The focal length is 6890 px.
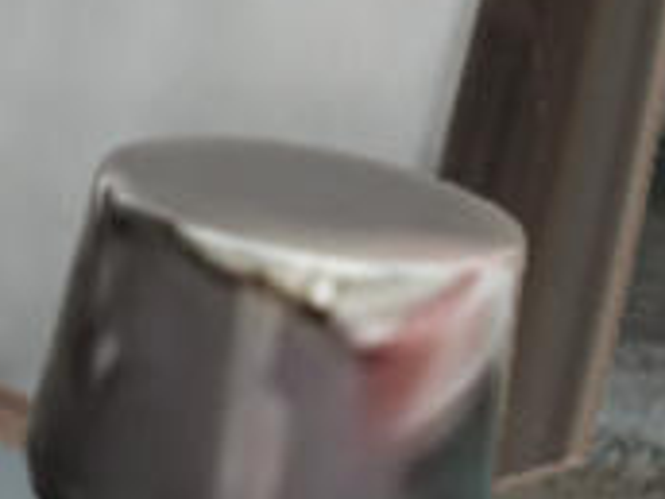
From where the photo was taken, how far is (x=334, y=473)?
0.79 metres

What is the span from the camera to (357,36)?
2.886 feet

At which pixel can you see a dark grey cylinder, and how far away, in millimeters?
(276,404), 786 millimeters

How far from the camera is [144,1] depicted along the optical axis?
2.902 ft

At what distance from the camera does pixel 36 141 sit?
89.1 centimetres

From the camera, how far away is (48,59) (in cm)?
89.0

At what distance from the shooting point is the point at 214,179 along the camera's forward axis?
808 mm

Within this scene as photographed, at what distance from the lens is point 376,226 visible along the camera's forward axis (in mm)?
801
